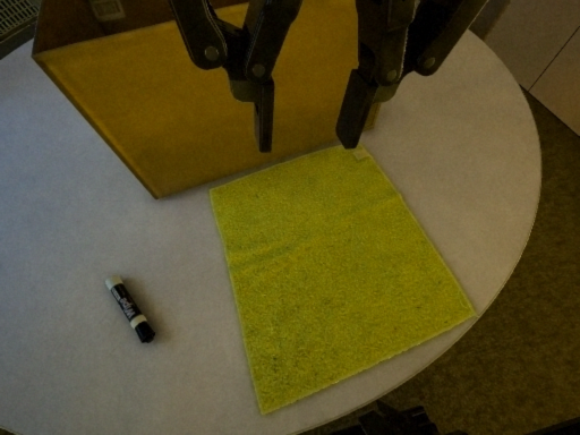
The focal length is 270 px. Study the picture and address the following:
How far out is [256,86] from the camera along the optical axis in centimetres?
11.9

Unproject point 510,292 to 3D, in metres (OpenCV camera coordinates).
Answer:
(0.883, 0.302, 1.071)

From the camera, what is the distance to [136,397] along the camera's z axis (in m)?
0.341

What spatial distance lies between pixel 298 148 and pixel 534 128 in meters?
0.475

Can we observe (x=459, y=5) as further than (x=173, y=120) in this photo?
No

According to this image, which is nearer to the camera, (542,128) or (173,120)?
(173,120)

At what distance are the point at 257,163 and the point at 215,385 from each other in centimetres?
36.4

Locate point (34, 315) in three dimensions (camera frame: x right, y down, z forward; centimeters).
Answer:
(-38.2, 14.7, 40.0)

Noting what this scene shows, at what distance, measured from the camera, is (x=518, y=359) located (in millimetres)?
956

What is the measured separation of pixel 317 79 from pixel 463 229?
33.3 cm

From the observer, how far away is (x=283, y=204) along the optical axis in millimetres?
472

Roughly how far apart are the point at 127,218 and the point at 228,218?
18.4cm

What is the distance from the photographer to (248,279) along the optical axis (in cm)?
40.8

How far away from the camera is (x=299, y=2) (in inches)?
3.61

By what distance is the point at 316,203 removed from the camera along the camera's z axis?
46.9 cm

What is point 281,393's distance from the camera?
332 millimetres
